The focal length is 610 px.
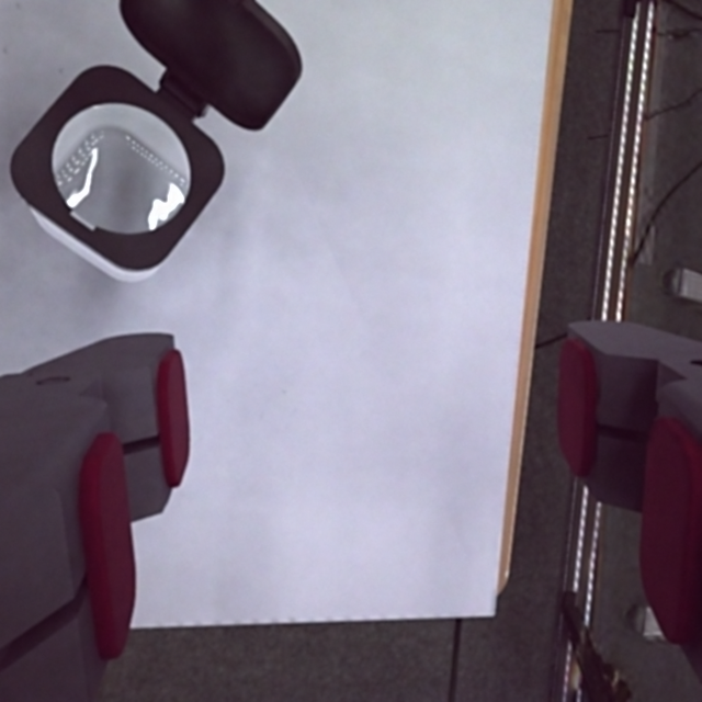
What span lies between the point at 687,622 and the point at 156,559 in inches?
12.76

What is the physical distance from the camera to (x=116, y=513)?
90 mm

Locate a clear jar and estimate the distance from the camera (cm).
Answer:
[115,140], 33.5 cm

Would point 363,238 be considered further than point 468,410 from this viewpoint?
No

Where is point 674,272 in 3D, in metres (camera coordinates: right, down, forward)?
(0.719, -0.174, 1.347)

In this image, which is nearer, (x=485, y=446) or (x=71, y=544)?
(x=71, y=544)

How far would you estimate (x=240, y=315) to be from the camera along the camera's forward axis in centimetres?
36.7

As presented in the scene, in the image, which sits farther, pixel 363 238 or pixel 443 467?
pixel 443 467

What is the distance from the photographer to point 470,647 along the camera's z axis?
47.05 inches

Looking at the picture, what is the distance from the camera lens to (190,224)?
0.28 metres

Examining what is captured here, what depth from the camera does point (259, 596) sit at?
14.77 inches

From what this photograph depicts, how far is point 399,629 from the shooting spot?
1136mm

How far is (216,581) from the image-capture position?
36.5 cm

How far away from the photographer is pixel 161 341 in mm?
157

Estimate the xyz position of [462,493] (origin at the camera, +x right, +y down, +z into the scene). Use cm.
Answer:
(7.9, 10.0, 42.8)

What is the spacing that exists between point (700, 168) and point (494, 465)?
4.241 feet

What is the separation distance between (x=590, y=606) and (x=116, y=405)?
1384 mm

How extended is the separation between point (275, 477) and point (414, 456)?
9.7 centimetres
